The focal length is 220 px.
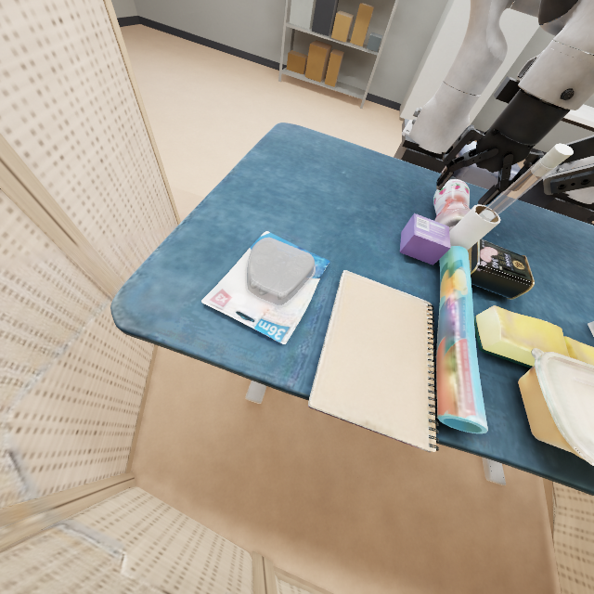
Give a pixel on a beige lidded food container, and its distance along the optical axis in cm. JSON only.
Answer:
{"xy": [537, 419], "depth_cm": 27.3}

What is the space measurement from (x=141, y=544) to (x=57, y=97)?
3.000 feet

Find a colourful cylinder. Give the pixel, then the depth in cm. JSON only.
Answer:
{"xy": [461, 368], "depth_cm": 26.7}

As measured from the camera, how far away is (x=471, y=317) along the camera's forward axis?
31.2cm

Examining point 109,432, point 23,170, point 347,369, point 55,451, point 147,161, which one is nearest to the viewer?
point 347,369

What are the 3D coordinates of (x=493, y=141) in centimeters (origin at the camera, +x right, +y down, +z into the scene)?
(33.1, -26.2, 37.4)

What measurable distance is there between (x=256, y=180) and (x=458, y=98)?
24.16 inches

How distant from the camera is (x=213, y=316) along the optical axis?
29.0 centimetres

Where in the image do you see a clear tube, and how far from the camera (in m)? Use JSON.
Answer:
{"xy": [536, 175], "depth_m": 0.281}

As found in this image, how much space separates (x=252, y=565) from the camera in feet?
2.022

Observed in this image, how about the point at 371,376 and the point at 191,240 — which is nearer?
the point at 371,376

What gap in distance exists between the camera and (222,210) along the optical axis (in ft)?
1.320

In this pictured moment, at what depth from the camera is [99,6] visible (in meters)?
0.506

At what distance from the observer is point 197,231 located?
0.364 meters

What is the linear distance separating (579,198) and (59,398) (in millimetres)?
1490

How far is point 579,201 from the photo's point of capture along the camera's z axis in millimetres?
706

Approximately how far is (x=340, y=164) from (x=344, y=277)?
0.382 meters

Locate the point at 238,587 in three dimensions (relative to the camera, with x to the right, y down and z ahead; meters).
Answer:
(-0.130, 0.644, 0.491)

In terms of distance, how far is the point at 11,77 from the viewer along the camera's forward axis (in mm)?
351

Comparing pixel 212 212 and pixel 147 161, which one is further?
pixel 147 161

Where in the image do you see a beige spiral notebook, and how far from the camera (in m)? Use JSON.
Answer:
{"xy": [390, 384], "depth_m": 0.272}
